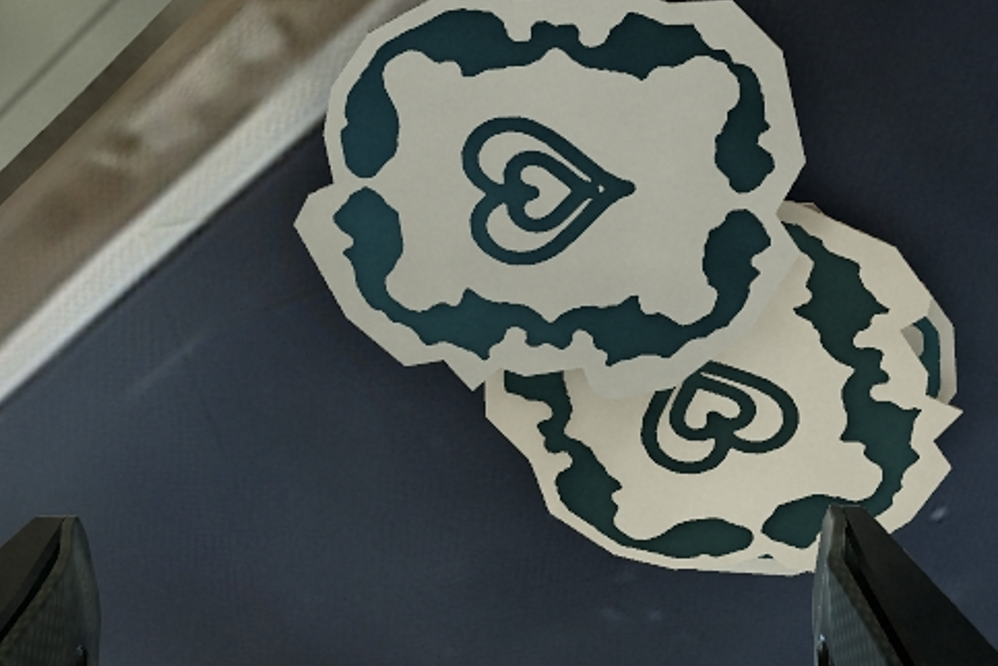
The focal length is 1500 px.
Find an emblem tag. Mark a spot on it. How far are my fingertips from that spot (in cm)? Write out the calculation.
Where the fingertips would meet: at (461, 580), depth ≈ 14.2 cm
Emblem tag: at (596, 133), depth ≈ 17.1 cm
Forward = object depth - fingertip depth = 17.1 - 14.2 = 2.9 cm
Right of the fingertips ≈ 1.4 cm
Down from the fingertips ≈ -4.3 cm
Distance = √(forward² + right² + down²) = √(2.9² + 1.4² + (-4.3)²) = 5.4 cm
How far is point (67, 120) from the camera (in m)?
0.187
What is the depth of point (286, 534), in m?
0.210
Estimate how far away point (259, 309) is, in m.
0.190
